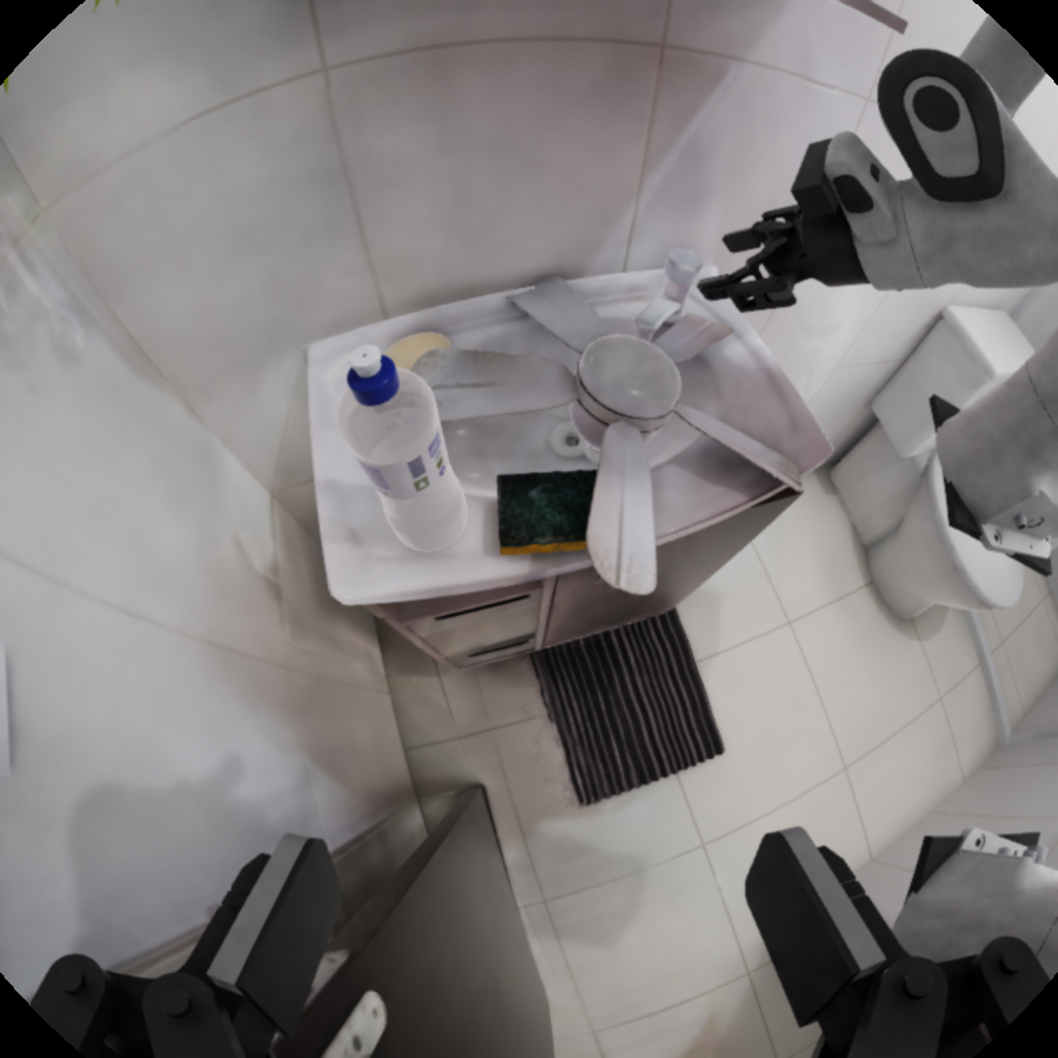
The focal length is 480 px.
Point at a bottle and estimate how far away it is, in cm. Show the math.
Location: (436, 509)
Endpoints: (369, 479), (445, 446)
Apparent size = sqrt((445 - 369)**2 + (479 - 446)**2) = 83 px
Actual size ~ 5.2 cm
Distance from the camera = focal length * actual size / apparent size = 480 * 5.2 / 83 = 30.1 cm
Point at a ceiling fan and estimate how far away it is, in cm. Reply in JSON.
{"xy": [620, 379], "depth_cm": 36.4}
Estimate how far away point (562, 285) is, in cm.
46.3
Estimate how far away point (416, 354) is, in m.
0.444
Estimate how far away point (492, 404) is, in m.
0.374
